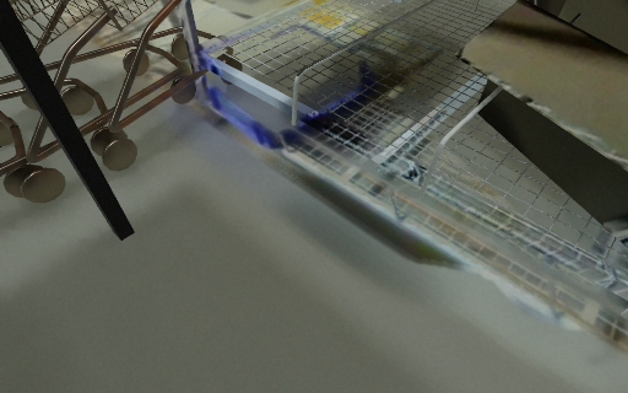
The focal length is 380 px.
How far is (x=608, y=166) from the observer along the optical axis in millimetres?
664

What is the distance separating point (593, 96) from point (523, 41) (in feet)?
0.561

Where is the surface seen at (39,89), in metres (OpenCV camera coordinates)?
(-0.433, -0.169, 0.598)

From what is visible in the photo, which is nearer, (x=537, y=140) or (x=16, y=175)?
(x=537, y=140)

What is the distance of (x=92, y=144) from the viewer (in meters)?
1.012

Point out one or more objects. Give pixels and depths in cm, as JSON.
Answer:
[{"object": "wire mesh rack", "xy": [475, 7], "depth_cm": 133.1}]

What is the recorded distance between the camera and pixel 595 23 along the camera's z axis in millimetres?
1003

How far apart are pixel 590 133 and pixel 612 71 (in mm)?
117

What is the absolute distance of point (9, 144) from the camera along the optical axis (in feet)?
3.584

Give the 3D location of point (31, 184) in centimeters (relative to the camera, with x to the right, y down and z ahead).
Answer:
(-66.8, -2.8, 89.4)

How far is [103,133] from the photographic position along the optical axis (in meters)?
1.010

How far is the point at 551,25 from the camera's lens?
67.7 centimetres

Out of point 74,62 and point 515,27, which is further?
point 74,62

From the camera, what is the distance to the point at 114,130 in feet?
3.142

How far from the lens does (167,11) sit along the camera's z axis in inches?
37.91

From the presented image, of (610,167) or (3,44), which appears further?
(610,167)

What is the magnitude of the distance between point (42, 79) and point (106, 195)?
269 millimetres

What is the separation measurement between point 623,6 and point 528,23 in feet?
1.513
